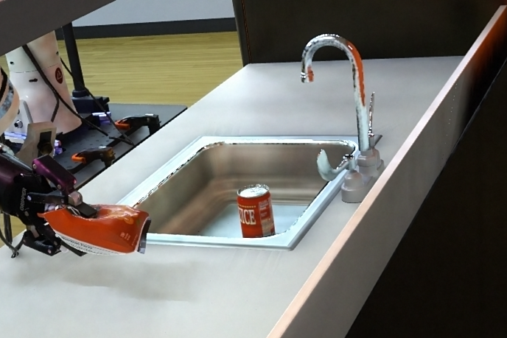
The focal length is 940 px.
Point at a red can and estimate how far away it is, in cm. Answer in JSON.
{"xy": [255, 204], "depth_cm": 155.5}
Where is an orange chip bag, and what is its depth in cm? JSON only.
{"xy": [102, 238], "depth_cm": 120.9}
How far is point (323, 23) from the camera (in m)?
2.189
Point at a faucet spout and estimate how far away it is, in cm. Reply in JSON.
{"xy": [305, 74], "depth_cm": 145.7}
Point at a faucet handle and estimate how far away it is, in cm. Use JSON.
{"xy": [333, 173], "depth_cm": 138.8}
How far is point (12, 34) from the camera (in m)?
0.496
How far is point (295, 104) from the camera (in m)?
1.954
